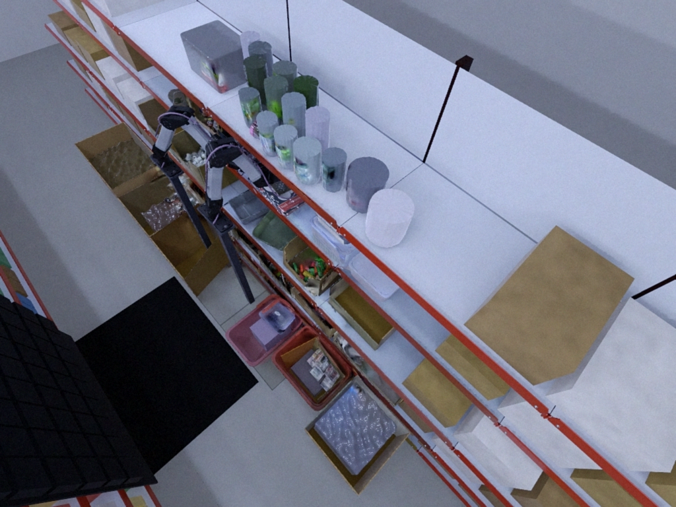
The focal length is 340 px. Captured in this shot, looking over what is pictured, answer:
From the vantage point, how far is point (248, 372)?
91.24 inches

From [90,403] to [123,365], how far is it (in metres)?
0.461

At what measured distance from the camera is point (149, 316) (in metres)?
2.477

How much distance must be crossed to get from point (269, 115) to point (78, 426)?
1.662 meters

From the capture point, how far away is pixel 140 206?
269.5 cm

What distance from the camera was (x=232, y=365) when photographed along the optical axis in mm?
2336

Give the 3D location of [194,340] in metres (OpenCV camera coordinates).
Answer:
(-1.002, 0.606, 2.408)

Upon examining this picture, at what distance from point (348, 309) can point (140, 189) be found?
189.4 cm

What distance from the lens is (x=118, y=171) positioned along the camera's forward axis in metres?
2.765

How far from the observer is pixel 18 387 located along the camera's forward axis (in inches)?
54.99

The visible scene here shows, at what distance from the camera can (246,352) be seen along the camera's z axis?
2.363m

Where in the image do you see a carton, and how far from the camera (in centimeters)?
(123, 187), 251.0 centimeters

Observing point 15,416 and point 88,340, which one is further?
point 88,340

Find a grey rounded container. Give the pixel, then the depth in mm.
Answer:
(219, 67), 1555 mm

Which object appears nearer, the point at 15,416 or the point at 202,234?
the point at 15,416

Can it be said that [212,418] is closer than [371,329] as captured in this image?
No

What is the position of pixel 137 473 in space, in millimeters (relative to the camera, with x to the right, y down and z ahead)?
(-1026, 1124, 1767)

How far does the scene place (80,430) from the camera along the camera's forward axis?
160.4 cm

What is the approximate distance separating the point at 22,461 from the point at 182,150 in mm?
1685
